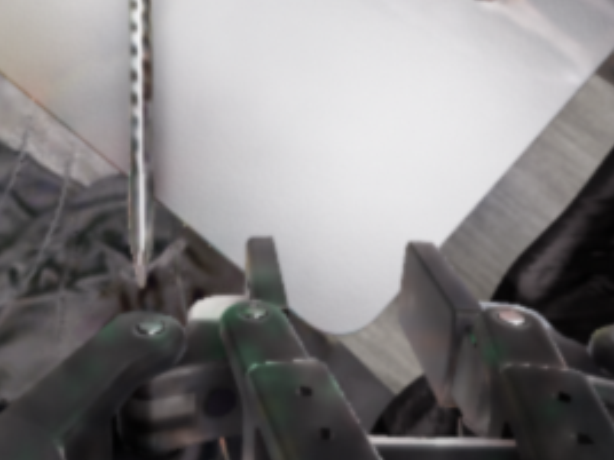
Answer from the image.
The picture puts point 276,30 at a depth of 28.5 cm.
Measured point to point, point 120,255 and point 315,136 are 92.9 cm apart.
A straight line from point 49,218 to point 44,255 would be 6.7 cm long.
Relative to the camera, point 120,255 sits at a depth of 115.8 cm.
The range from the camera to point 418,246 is 16.7 cm.
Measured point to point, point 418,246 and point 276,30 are 15.1 cm apart.
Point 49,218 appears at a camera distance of 114.7 cm.
